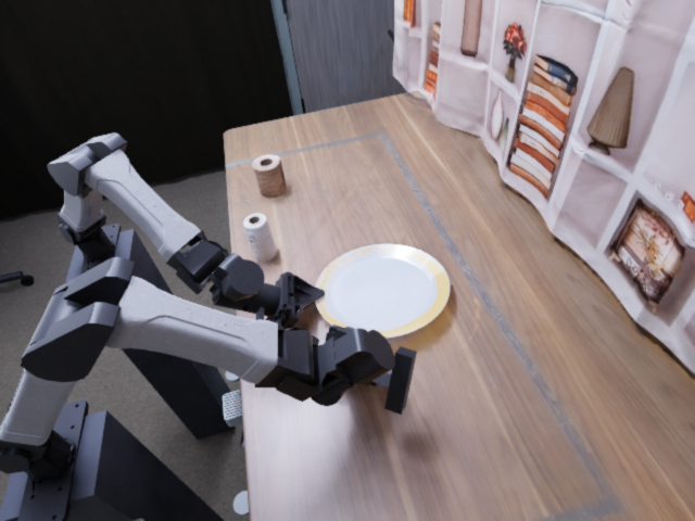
The tan roll at 272,179 and the white spool at 254,233 sit about 9 inches from each other.
The white plate at 404,291 and the point at 648,64 sit about 20 inches from each other.
The point at 478,117 and the point at 554,516 sit about 37 inches from each other.
The point at 436,194 and the point at 300,161 sit about 16 inches from each other.
The point at 126,386 and the point at 127,416 sit about 5 inches from each other.
